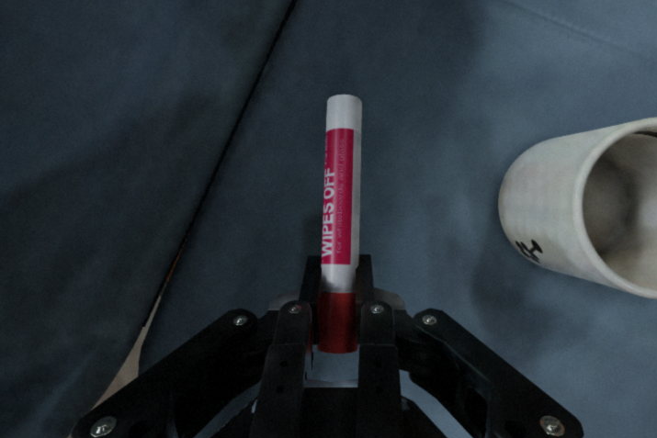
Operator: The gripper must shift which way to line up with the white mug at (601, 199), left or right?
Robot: For the white mug at (601, 199), it's right.
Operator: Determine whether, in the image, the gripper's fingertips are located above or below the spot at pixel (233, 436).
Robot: In the image, the gripper's fingertips are above the spot at pixel (233, 436).
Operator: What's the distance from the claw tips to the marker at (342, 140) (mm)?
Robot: 63 millimetres from the fingertips.
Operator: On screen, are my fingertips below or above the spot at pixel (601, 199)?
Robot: The fingertips appear below the spot at pixel (601, 199) in the image.
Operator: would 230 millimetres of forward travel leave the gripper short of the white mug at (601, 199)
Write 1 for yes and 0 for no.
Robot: 0
